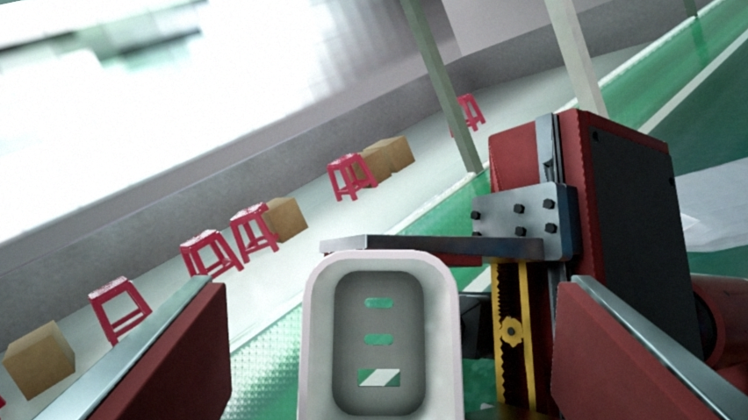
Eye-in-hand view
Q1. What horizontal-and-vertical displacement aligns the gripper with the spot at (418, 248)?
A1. right 0.008 m, then up 0.005 m

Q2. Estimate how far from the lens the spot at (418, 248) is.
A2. about 0.118 m

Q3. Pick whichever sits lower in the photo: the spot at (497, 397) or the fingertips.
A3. the spot at (497, 397)

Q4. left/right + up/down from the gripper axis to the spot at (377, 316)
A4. left 0.002 m, then down 0.019 m

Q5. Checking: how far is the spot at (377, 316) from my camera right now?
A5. about 0.132 m

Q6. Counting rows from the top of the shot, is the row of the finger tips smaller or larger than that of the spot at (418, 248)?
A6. larger

